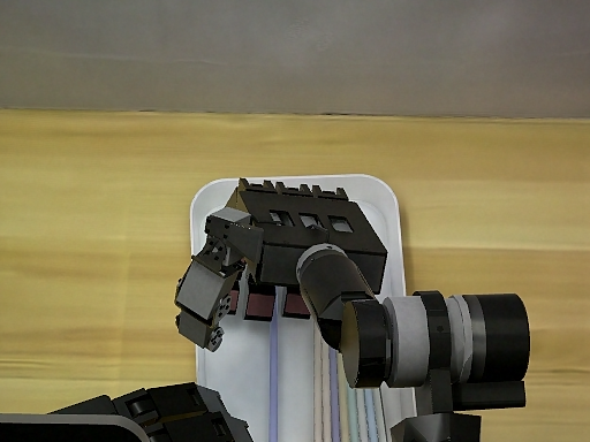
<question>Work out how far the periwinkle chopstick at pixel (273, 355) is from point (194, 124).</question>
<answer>I get 0.8 ft.</answer>
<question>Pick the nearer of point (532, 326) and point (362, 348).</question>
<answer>Closer: point (362, 348)</answer>
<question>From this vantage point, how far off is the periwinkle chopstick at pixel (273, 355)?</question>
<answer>Around 6.7 ft.</answer>
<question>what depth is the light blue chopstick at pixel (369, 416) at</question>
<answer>The depth is 6.6 ft.</answer>
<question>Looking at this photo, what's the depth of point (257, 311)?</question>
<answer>Point (257, 311) sits about 6.7 ft away.</answer>
